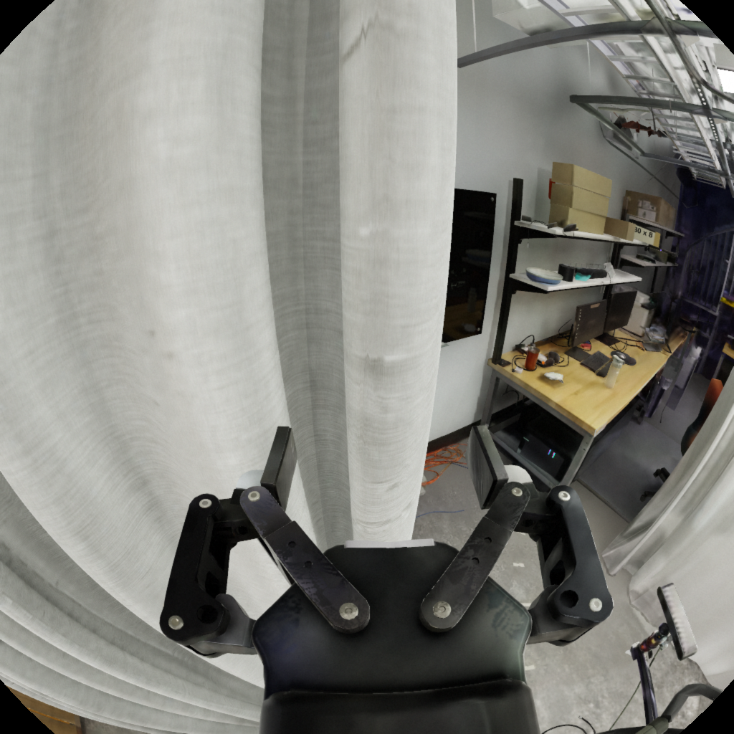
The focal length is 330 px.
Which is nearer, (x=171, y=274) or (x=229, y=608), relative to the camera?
(x=229, y=608)

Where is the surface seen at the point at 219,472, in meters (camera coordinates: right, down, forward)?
(-0.102, 0.073, 0.207)

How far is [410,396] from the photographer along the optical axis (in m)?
0.242

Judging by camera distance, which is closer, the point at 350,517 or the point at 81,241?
the point at 81,241

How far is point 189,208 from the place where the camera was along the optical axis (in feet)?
0.434

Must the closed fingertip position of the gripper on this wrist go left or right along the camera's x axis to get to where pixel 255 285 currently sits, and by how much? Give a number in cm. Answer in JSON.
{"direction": "left", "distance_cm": 7.3}

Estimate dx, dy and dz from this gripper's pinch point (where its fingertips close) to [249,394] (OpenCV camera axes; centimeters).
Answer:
(-8.0, -1.3, 2.6)

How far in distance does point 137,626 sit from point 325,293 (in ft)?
2.117

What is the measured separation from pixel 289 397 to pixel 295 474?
9.7 cm

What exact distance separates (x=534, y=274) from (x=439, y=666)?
6.387 ft

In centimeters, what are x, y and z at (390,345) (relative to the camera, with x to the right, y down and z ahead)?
(1.5, -1.4, 21.3)

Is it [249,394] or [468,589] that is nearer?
[468,589]

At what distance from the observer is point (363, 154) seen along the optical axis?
0.155m

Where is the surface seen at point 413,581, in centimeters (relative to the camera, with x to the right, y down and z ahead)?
(1.4, 6.5, 8.6)

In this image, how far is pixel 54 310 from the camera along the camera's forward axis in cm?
15.7

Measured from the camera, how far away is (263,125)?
20.9 centimetres

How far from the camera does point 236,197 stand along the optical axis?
14.9cm

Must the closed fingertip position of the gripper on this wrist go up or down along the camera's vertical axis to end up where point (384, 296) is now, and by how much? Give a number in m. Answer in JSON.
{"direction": "up", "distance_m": 0.072}

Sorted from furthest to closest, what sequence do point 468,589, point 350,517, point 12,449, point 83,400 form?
point 350,517 → point 83,400 → point 12,449 → point 468,589

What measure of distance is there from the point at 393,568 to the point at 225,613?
54mm

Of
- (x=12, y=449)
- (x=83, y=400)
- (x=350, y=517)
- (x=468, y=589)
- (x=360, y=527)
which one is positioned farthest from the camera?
(x=350, y=517)

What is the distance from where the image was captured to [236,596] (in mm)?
377

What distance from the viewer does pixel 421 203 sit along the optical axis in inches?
6.65

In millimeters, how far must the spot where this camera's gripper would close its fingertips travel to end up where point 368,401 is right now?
71

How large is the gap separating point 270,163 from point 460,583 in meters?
0.298

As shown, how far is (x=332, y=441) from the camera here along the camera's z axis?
40.4 centimetres
